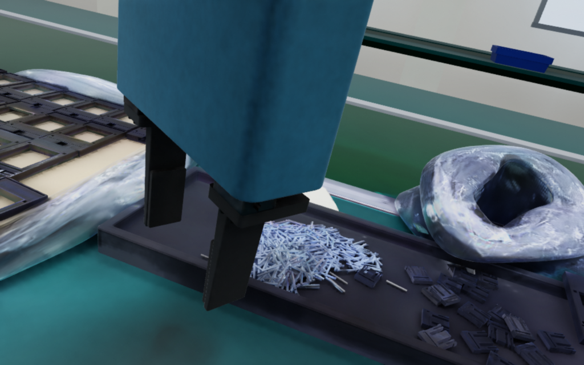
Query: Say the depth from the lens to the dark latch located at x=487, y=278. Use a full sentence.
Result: The z-distance from the camera to the dark latch located at x=487, y=278 is 15.1 inches.
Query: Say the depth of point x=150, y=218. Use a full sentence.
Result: The z-distance from the camera to point x=150, y=218 is 10.2 inches.
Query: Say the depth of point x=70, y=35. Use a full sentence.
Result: The z-distance from the camera to point x=70, y=35 is 46.1 inches.
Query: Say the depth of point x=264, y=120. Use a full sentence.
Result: The z-distance from the camera to point x=264, y=120 is 5.4 inches.
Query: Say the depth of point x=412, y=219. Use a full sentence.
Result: The z-distance from the camera to point x=412, y=219 is 18.0 inches.
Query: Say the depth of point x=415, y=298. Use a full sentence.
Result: The z-distance from the camera to point x=415, y=298 is 13.6 inches.
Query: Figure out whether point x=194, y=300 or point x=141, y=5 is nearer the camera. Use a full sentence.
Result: Between point x=141, y=5 and point x=194, y=300, the one that comes first in depth is point x=141, y=5.
